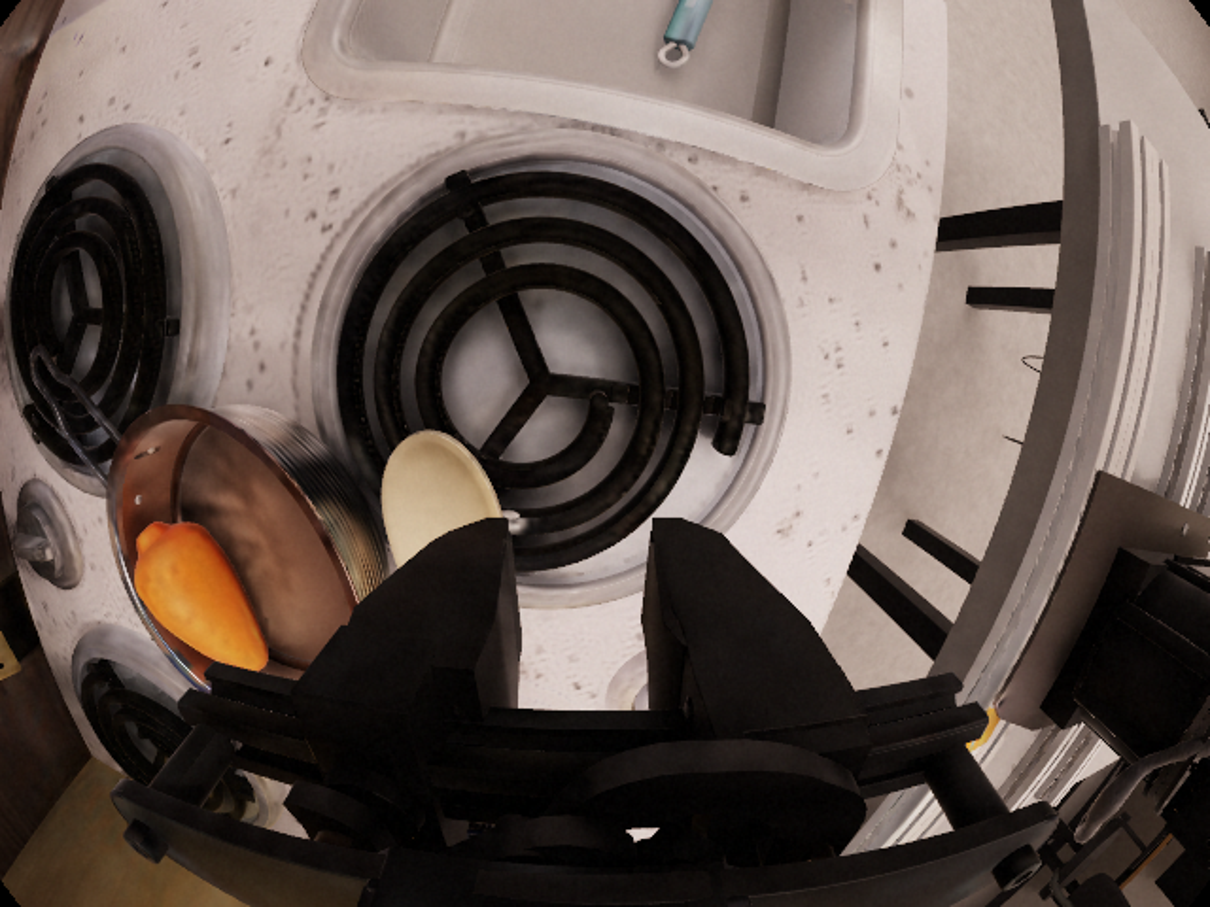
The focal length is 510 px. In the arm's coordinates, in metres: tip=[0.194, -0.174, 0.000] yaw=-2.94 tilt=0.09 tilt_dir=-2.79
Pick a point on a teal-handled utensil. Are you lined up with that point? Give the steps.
Teal-handled utensil: pixel (679, 27)
Spot straight below the gripper: (577, 502)
Error right in the image ~ 0.043 m
Error up in the image ~ 0.172 m
Image right, in the arm's axes = (cos(yaw), sin(yaw)) = (cos(-2.94), sin(-2.94)) = (-0.980, -0.200)
Image up, in the arm's axes = (-sin(yaw), cos(yaw)) = (0.200, -0.980)
Move = error right * image right + error up * image up = 0.043 * (-0.980, -0.200) + 0.172 * (0.200, -0.980) = (-0.008, -0.177) m
New position = tip + move = (0.194, -0.174) + (-0.008, -0.177) = (0.186, -0.351) m
Length of the move = sqrt((-0.008)**2 + (-0.177)**2) = 0.177 m
Lined up (within 0.02 m)? 0.177 >= 0.02, so no
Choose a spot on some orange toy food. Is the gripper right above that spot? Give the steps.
Orange toy food: pixel (205, 601)
Spot straight below the gripper: (577, 502)
Error right in the image ~ -0.107 m
Error up in the image ~ -0.024 m
Image right, in the arm's axes = (cos(yaw), sin(yaw)) = (cos(-2.94), sin(-2.94)) = (-0.980, -0.200)
Image up, in the arm's axes = (-sin(yaw), cos(yaw)) = (0.200, -0.980)
Move = error right * image right + error up * image up = -0.107 * (-0.980, -0.200) + (-0.024) * (0.200, -0.980) = (0.100, 0.045) m
New position = tip + move = (0.194, -0.174) + (0.100, 0.045) = (0.294, -0.129) m
Length of the move = sqrt(0.100**2 + 0.045**2) = 0.110 m
Lined up (within 0.02 m)? 0.110 >= 0.02, so no
